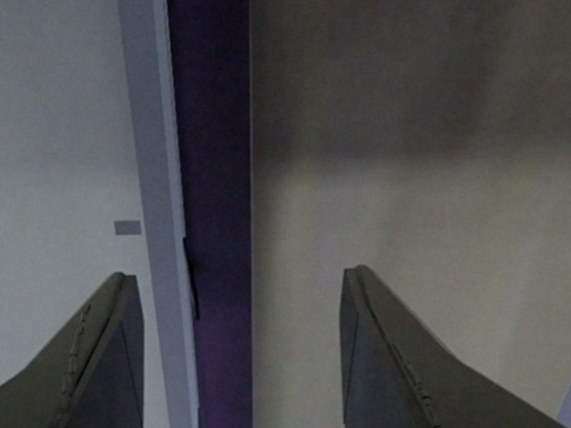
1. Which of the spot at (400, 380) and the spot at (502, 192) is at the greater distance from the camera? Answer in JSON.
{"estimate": "spot at (502, 192)"}
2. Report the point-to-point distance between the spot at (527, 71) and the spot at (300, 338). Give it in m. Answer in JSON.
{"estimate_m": 0.072}
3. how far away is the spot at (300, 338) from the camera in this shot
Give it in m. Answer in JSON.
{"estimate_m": 0.221}
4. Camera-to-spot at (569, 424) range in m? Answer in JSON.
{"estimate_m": 0.384}
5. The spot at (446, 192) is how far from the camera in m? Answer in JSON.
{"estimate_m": 0.190}
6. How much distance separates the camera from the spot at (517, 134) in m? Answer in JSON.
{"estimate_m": 0.180}
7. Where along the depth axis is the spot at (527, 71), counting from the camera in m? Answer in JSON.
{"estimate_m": 0.170}
